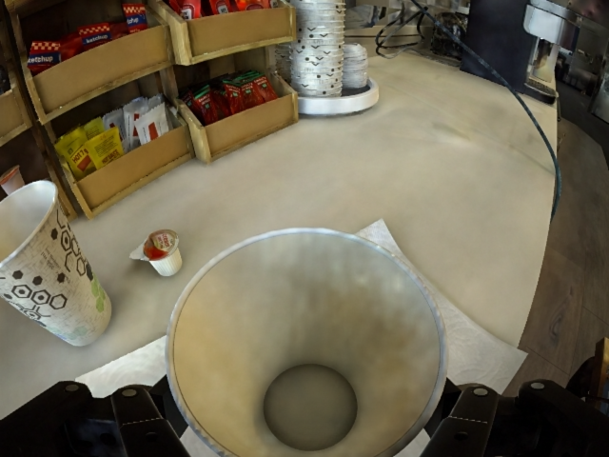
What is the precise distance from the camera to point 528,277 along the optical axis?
0.23m

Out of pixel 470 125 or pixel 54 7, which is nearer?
pixel 54 7

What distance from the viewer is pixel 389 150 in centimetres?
38.5

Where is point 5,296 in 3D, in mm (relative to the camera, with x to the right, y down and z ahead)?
(-188, 43, 116)

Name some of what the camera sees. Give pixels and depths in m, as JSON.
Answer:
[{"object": "round white tray", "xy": [325, 108], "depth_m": 0.440}, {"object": "paper cup", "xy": [28, 258], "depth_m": 0.117}, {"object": "ketchup sachet", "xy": [139, 14], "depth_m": 0.229}]

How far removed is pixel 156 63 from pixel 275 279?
29.2 centimetres

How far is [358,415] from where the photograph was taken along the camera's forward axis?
0.15 metres

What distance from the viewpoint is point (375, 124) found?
445 mm

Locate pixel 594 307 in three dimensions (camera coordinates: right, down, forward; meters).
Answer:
(1.608, 0.436, 1.051)

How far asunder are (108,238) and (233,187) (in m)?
0.15

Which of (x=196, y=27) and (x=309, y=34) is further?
(x=309, y=34)

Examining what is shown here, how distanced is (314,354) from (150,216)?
0.758 feet

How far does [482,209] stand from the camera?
29.9 cm

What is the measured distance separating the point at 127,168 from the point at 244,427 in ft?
1.03

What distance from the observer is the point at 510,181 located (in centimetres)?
34.3

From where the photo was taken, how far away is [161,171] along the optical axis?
0.34m

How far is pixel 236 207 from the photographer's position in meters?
0.30

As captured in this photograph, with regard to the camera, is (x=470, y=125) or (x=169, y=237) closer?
(x=169, y=237)
